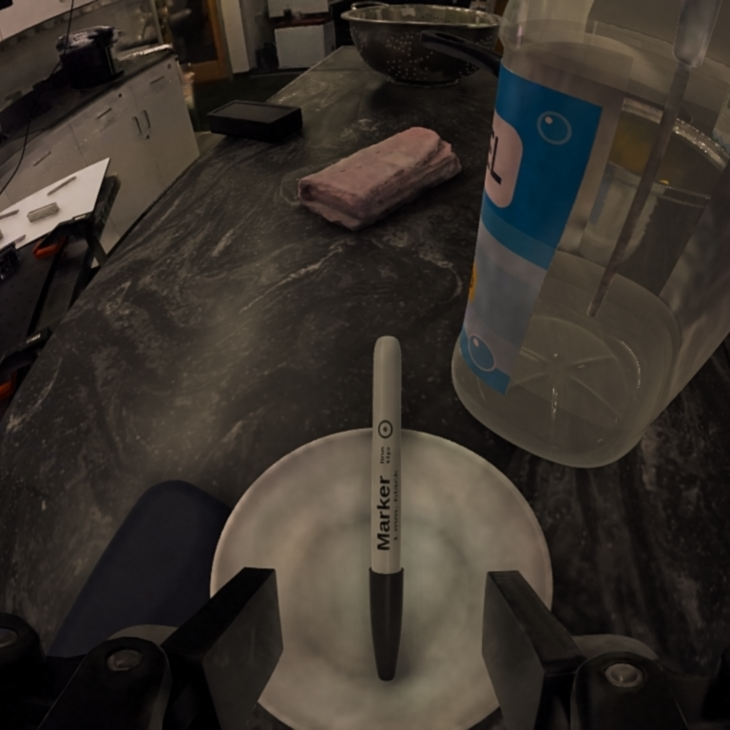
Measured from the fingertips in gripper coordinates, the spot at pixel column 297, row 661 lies 3.6 cm to the left, 5.8 cm down and 5.8 cm forward.
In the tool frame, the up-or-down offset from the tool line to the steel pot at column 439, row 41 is 36.7 cm up.
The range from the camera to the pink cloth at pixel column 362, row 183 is 30.1 cm.
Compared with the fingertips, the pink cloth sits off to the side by 2.4 cm to the left.
